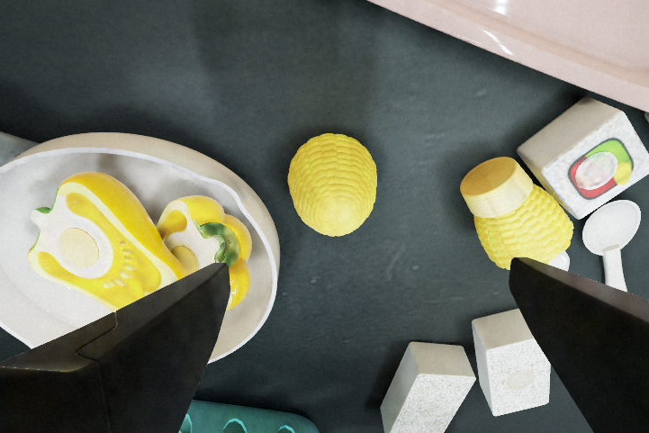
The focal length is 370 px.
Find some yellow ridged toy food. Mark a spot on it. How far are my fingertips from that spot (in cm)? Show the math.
Where the fingertips would meet: at (370, 278), depth: about 10.9 cm
Yellow ridged toy food: at (337, 163), depth: about 13.7 cm
Ahead = object depth - fingertip depth = 13.7 - 10.9 = 2.8 cm
Right of the fingertips: about -1.0 cm
Down from the fingertips: about -3.4 cm
Total distance = sqrt(ahead^2 + right^2 + down^2) = sqrt(2.8^2 + (-1.0)^2 + (-3.4)^2) = 4.5 cm
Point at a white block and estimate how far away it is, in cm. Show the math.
Position in the image: (573, 152)
Opposite edges: (558, 116), (617, 194)
Size in the image = sqrt((617 - 558)^2 + (194 - 116)^2) = 98 px
True size: about 4.2 cm
Depth = focal length * true size / size in the image = 370 * 4.2 / 98 = 15.9 cm
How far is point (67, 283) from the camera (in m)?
0.141
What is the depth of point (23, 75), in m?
0.135
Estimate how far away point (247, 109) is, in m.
0.148
